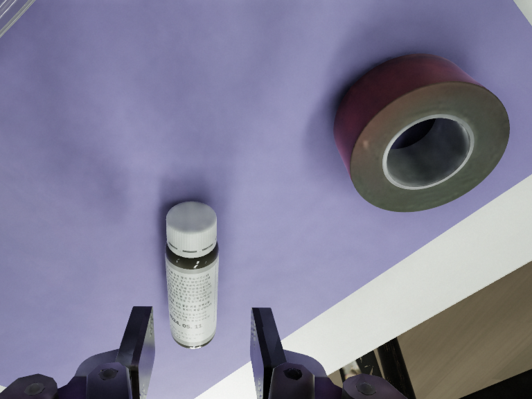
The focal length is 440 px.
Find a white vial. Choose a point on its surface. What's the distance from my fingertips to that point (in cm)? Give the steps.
Where the fingertips would meet: pixel (202, 327), depth: about 17.0 cm
White vial: pixel (199, 241), depth: about 17.6 cm
Forward = object depth - fingertip depth = 17.6 - 17.0 = 0.6 cm
Right of the fingertips: about -0.1 cm
Down from the fingertips: about -3.3 cm
Distance = sqrt(forward^2 + right^2 + down^2) = sqrt(0.6^2 + (-0.1)^2 + (-3.3)^2) = 3.4 cm
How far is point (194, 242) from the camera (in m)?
0.176
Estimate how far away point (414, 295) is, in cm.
23.7
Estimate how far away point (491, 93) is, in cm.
13.5
